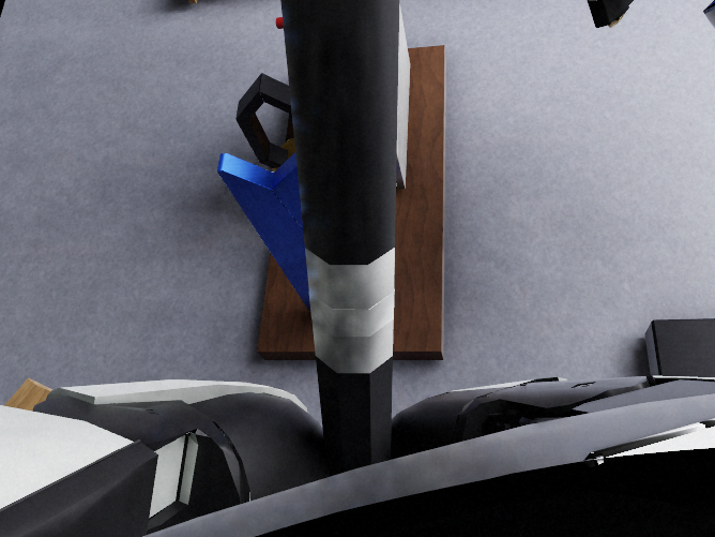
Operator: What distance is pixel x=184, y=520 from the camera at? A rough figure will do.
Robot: 9 cm
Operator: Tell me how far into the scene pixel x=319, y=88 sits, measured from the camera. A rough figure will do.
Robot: 6 cm
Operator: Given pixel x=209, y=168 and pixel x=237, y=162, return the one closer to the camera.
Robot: Pixel x=237, y=162
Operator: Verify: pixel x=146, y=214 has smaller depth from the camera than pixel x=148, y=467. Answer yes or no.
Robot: No
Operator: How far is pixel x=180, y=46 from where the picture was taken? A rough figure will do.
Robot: 43 cm
